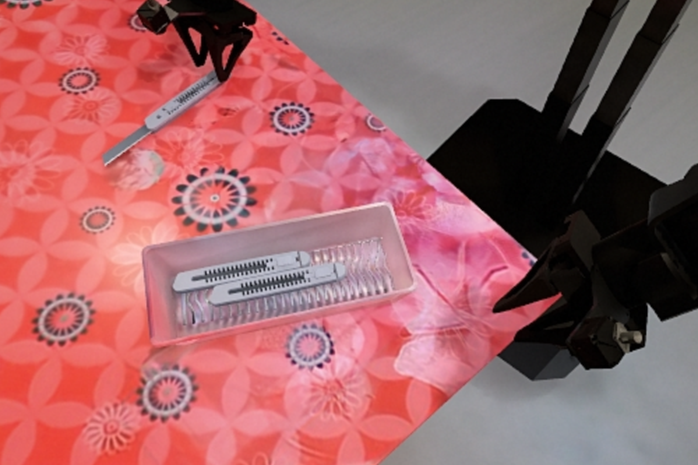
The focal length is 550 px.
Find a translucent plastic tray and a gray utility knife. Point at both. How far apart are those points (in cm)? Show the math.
Translucent plastic tray: pixel (299, 235), depth ≈ 64.1 cm
Gray utility knife: pixel (165, 112), depth ≈ 75.3 cm
Gap in the image plane ≈ 26.6 cm
Depth gap = 75.3 - 64.1 = 11.2 cm
Straight-line distance = sqrt(gap in the image plane^2 + depth gap^2) = sqrt(26.6^2 + 11.2^2) = 28.9 cm
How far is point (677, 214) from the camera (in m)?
0.37
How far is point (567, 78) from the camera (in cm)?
105.7
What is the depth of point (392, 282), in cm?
64.5
